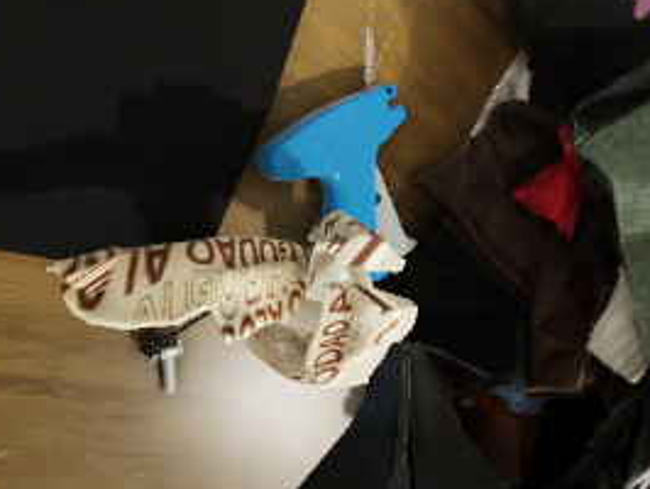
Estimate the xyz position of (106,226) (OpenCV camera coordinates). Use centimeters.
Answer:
(-10.1, -0.9, 23.3)

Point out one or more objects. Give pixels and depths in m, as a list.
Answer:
- cream printed cloth (211, 267): 0.195 m
- dark brown garment (504, 243): 0.326 m

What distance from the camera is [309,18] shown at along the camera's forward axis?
0.870 feet

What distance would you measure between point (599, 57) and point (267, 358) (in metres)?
0.279

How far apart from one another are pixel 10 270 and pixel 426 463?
0.741 feet

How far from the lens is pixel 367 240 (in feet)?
0.663

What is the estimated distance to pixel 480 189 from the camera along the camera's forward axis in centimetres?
33.9

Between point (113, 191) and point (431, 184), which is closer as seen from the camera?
point (113, 191)

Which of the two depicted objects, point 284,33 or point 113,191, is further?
point 284,33

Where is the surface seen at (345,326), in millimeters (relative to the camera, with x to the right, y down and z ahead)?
(13, 35, 187)

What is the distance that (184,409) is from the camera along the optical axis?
27.8 cm

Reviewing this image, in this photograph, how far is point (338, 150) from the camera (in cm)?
26.6

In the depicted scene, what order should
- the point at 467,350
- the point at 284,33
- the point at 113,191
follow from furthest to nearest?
1. the point at 467,350
2. the point at 284,33
3. the point at 113,191

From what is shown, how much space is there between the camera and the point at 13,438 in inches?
9.40

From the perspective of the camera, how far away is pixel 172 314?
17.8 cm

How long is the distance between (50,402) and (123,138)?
0.136 meters

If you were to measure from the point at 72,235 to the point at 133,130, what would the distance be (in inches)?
2.26

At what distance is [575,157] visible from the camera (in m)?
0.304
